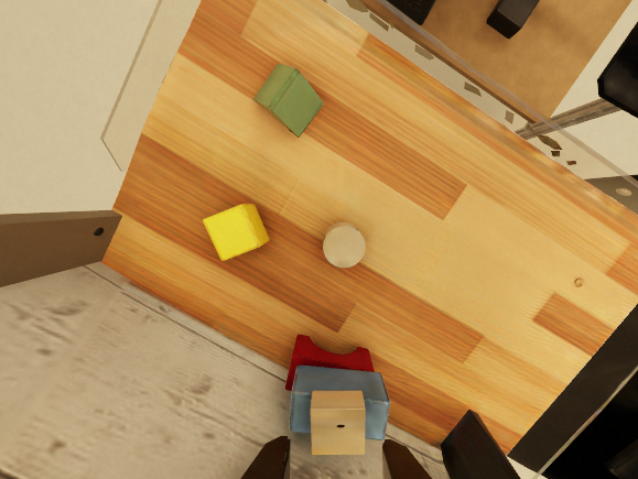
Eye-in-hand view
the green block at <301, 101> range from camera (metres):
0.17
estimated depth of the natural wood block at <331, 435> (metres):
0.14
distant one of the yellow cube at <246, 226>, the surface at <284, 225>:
surface at <284, 225>
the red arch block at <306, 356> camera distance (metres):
0.18
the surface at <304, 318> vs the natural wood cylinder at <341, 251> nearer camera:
natural wood cylinder at <341, 251>
